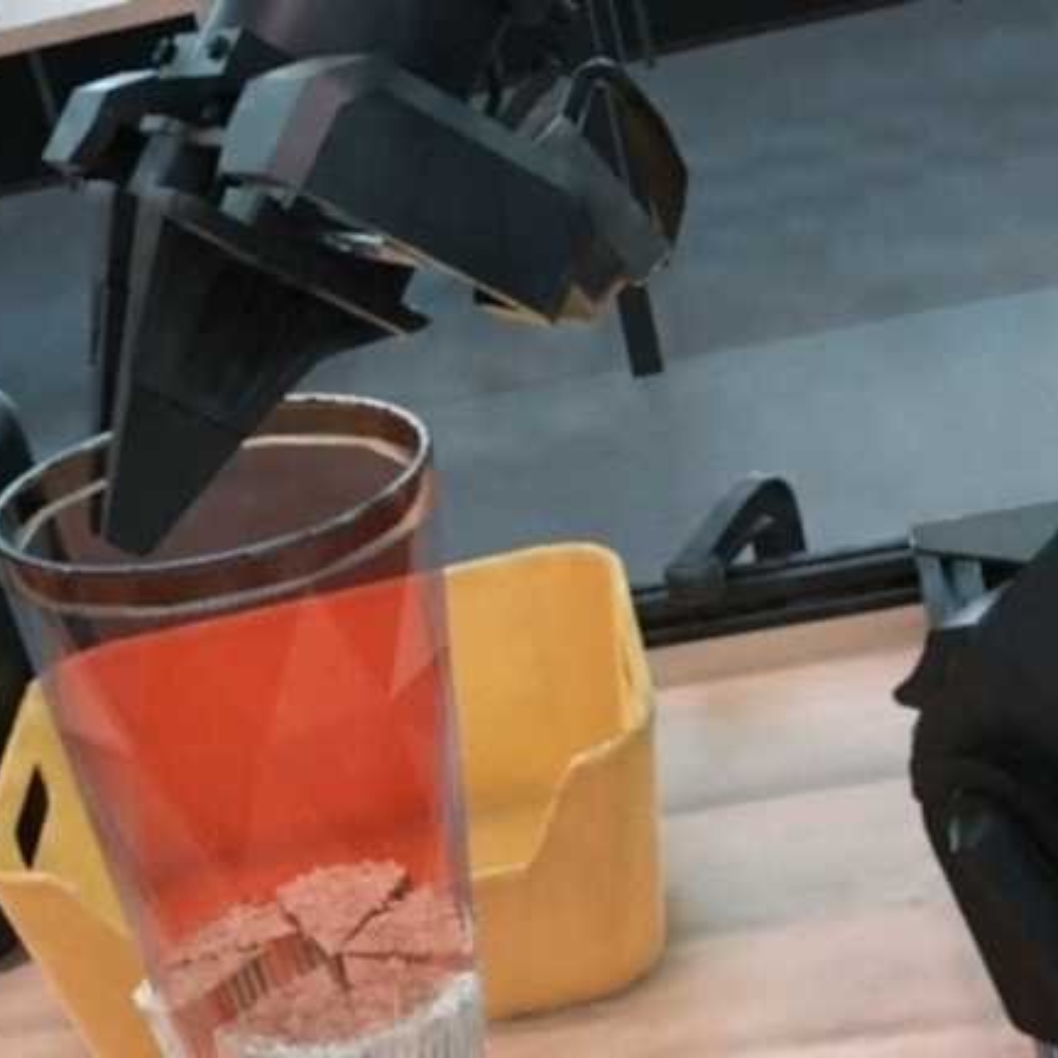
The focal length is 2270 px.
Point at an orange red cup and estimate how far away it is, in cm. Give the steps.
Location: (221, 706)
Endpoints: (71, 773), (455, 695)
Apparent size = sqrt((455 - 71)^2 + (773 - 695)^2) = 392 px
Actual size: about 7.6 cm
Distance from the camera = focal length * actual size / apparent size = 2270 * 7.6 / 392 = 44.0 cm
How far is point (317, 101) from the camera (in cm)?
38.5
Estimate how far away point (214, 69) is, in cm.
45.0
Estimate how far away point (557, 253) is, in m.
0.403
